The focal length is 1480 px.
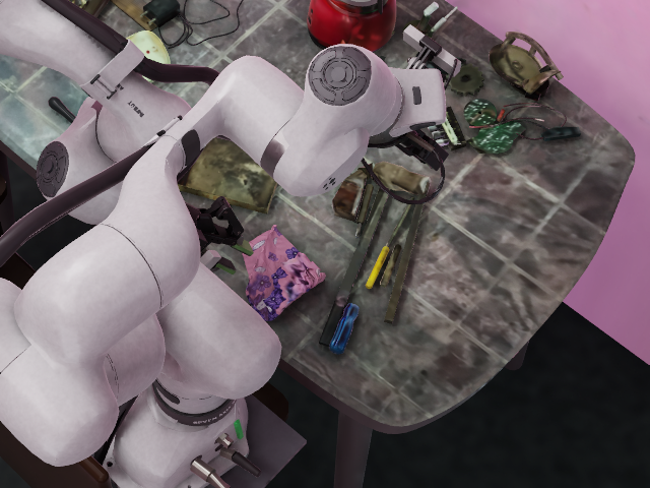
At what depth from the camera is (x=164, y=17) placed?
2.45 metres

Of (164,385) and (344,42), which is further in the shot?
(344,42)

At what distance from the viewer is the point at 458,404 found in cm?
218.9

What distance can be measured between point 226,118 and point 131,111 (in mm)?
195

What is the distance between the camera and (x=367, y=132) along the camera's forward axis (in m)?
1.66

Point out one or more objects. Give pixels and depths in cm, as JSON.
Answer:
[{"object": "pink patterned cloth", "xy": [273, 271], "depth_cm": 222.8}, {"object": "green circuit board", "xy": [486, 135], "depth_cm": 238.8}, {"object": "rusty block", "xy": [344, 202], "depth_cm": 229.8}, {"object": "sprocket", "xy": [473, 75], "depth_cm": 244.3}]

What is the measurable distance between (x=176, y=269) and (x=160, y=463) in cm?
57.1

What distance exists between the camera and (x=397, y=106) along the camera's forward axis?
5.541 feet

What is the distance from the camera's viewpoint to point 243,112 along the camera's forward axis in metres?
1.64

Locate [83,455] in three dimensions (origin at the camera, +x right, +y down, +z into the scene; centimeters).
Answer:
(-24.7, 21.7, 151.4)

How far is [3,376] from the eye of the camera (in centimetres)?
149.4

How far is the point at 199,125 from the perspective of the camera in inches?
63.90

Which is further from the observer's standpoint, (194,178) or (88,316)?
(194,178)

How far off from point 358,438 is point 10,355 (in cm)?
99.2

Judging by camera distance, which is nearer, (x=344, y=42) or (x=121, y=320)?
(x=121, y=320)

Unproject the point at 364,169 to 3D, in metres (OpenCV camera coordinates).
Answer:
(0.062, -0.118, 2.334)

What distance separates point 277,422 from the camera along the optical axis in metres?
2.13

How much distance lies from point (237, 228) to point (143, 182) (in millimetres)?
494
